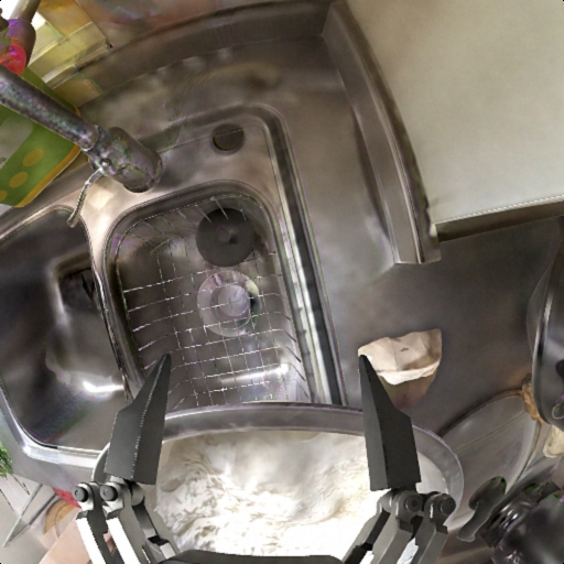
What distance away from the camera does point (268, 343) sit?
44.2cm

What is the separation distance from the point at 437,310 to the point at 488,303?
80mm

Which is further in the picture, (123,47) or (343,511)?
(343,511)

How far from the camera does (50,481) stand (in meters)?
0.288

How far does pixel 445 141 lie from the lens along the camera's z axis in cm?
14.7

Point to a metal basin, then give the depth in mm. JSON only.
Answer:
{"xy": [270, 420], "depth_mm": 148}

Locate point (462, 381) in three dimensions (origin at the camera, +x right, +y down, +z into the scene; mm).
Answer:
(224, 124, 274)

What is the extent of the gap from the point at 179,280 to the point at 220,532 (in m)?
0.396

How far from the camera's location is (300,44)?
24.2 cm

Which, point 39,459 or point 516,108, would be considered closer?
point 516,108

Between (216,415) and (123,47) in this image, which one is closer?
(216,415)

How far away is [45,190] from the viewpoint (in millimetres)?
251

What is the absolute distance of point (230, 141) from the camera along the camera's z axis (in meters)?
0.264

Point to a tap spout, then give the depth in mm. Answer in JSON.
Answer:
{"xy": [119, 147], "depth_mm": 184}

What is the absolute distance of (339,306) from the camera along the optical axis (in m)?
0.265

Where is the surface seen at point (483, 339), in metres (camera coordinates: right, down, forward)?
(0.249, 0.072, 0.270)

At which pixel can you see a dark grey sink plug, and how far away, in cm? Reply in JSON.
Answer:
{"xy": [240, 235], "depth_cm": 33.2}

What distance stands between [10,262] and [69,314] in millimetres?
191

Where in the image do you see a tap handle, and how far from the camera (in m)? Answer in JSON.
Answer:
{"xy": [100, 171], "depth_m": 0.187}

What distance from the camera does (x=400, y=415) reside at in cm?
8.7

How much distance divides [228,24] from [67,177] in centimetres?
26.2
